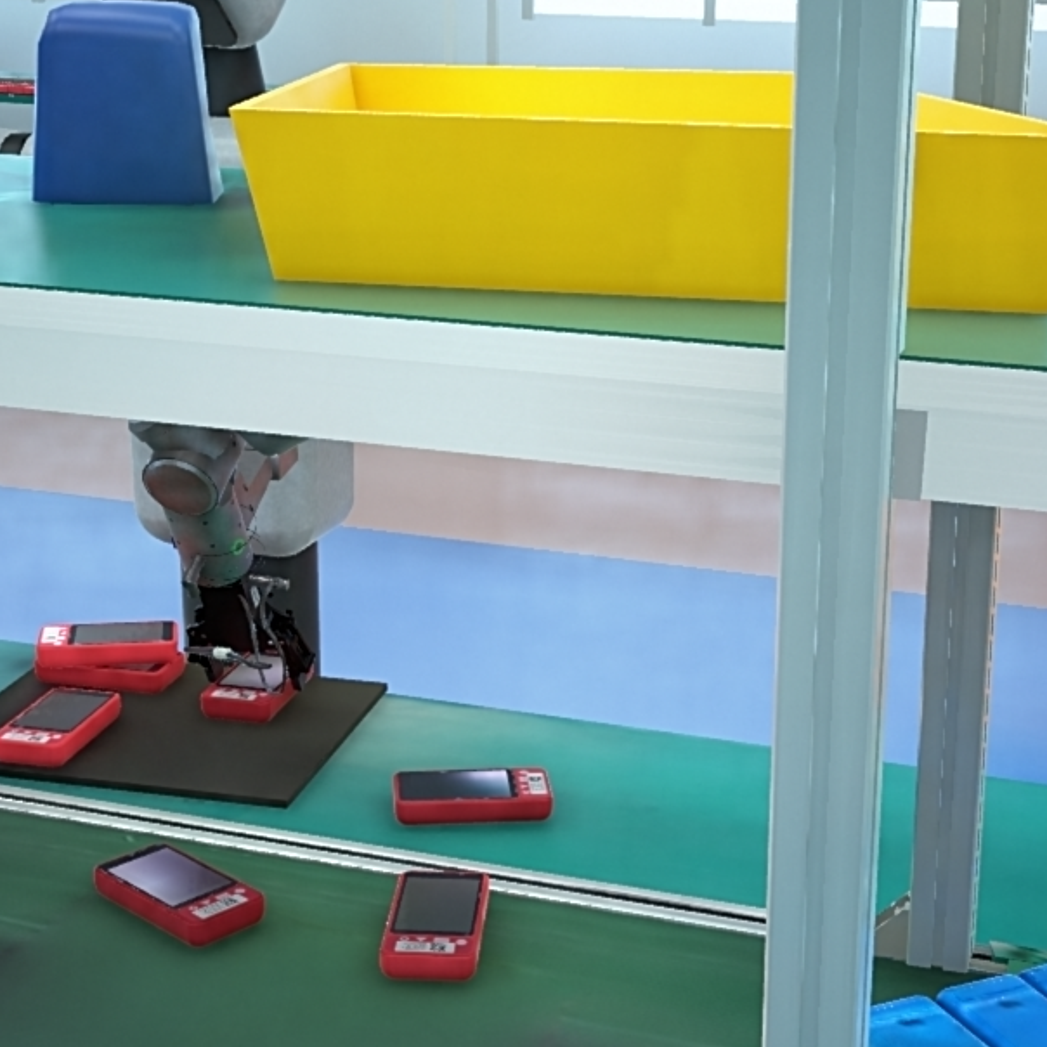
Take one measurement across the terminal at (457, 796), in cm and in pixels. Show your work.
Physical size ~ 12.1 cm
Opposite edges: (393, 798), (552, 794)
Size in the image = sqrt((552 - 393)**2 + (798 - 794)**2) = 159 px
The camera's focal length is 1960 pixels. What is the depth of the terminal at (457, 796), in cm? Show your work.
Distance = focal length * physical size / size in the image = 1960 * 12.1 / 159 = 149.2 cm
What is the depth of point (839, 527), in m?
0.757
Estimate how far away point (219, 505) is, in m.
1.523
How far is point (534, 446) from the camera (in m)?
0.811
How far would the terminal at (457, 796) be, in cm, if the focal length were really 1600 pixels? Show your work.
Distance = focal length * physical size / size in the image = 1600 * 12.1 / 159 = 121.8 cm
